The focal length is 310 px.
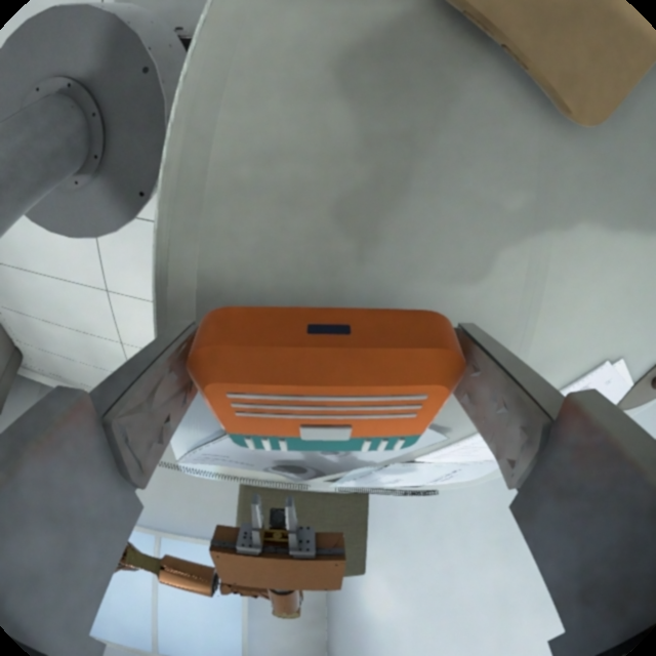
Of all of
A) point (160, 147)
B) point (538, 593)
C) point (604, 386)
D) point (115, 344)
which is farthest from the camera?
point (115, 344)

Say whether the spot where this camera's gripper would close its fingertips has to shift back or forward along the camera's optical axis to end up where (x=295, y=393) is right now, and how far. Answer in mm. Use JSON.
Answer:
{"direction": "back", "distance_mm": 16}

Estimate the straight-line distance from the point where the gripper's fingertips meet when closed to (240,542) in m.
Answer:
0.32

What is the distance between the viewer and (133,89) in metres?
0.32

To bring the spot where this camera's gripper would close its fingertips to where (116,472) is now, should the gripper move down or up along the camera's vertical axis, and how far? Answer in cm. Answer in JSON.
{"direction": "down", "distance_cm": 1.6}

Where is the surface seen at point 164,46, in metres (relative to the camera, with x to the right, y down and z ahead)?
(-0.277, -0.477, 0.306)

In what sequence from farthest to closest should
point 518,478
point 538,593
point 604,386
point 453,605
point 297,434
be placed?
point 453,605, point 538,593, point 604,386, point 297,434, point 518,478

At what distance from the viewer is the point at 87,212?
0.49m

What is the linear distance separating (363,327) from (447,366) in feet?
0.06

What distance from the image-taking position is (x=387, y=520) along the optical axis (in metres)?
1.44

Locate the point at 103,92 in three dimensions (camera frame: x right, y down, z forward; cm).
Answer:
(-38.2, -40.0, 30.6)

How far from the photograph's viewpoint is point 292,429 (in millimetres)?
69

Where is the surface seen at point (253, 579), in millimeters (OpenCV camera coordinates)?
(-91, 309, 278)

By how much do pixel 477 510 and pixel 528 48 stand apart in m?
1.28

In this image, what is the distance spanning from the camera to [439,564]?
982 millimetres

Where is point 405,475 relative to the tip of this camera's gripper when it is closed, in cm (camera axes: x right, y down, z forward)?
(13.3, 24.6, 39.8)

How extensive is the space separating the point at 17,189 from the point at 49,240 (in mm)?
1007

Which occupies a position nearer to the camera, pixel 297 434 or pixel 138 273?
pixel 297 434

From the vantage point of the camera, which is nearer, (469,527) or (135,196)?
(135,196)

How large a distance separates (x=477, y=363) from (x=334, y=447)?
1.71 inches

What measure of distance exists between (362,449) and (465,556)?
4.230 feet

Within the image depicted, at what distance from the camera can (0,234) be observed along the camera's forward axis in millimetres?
241

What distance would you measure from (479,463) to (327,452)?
12.82 inches

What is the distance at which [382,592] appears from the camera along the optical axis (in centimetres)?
122.9

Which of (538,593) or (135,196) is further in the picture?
(538,593)

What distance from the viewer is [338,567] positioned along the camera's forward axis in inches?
10.70

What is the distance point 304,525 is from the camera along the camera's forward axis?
2.031 ft
